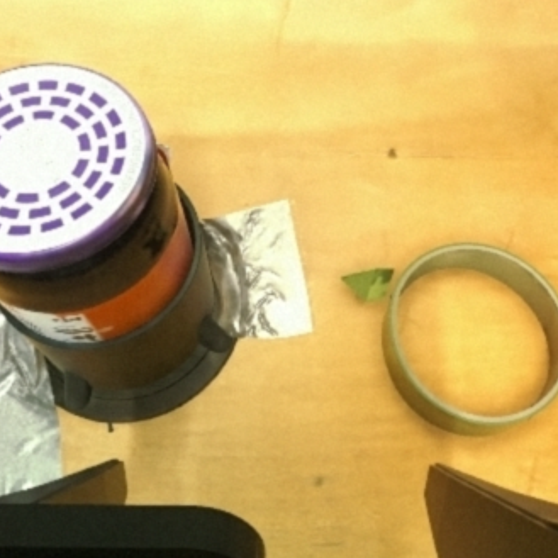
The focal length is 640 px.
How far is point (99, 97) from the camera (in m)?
0.191
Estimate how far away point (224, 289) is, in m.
0.300
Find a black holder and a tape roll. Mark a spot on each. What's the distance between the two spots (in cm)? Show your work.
Black holder: pixel (187, 350), depth ≈ 27.5 cm
Tape roll: pixel (453, 421), depth ≈ 26.5 cm
Difference across the image ≈ 11.6 cm
Depth difference = 27.5 − 26.5 = 1.0 cm
Straight-line distance = √(difference across the image² + depth difference²) = √(11.6² + 1.0²) = 11.6 cm
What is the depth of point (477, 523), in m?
0.121
